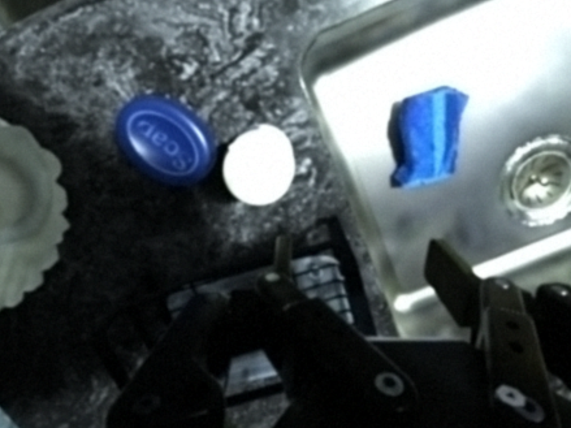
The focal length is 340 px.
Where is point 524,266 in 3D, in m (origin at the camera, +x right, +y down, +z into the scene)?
(0.338, 0.073, 0.478)

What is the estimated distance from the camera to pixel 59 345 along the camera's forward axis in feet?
1.134

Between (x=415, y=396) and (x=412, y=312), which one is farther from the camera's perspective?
(x=412, y=312)

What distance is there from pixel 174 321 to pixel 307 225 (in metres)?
0.209

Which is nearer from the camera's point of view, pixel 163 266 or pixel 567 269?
pixel 163 266

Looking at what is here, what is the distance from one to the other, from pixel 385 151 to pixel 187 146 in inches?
10.57

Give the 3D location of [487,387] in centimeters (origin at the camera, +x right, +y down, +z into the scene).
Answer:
(4.8, 4.1, 8.2)

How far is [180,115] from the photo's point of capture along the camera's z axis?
0.799 ft

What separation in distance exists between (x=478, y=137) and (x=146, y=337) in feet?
1.421

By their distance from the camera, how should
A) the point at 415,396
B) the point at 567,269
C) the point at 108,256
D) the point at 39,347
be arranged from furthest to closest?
the point at 567,269 → the point at 39,347 → the point at 108,256 → the point at 415,396

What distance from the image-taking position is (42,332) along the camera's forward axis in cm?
34.0

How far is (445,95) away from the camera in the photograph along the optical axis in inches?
14.87

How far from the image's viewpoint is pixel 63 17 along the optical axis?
0.248m

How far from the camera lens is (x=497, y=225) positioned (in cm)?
47.2

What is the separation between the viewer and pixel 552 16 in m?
0.380

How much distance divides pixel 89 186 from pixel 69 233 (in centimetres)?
4.8

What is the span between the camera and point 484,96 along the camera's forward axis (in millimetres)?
411
